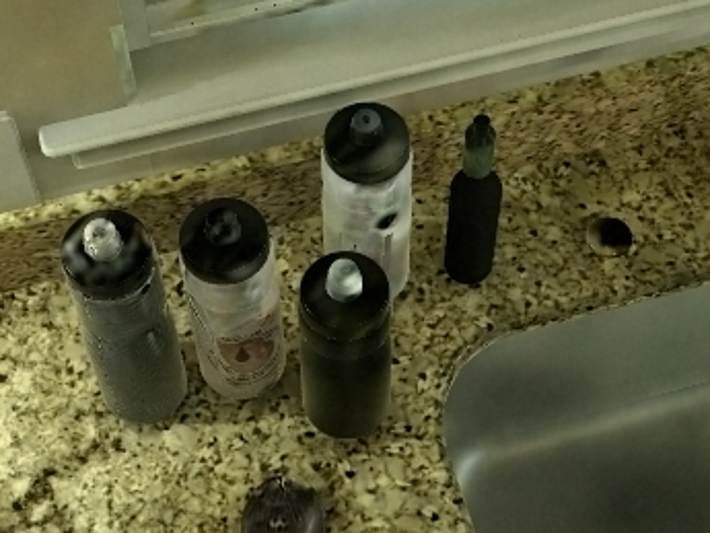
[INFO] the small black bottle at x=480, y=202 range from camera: 1.29 meters
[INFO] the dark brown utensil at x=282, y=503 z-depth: 1.29 meters
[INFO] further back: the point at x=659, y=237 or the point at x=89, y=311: the point at x=659, y=237
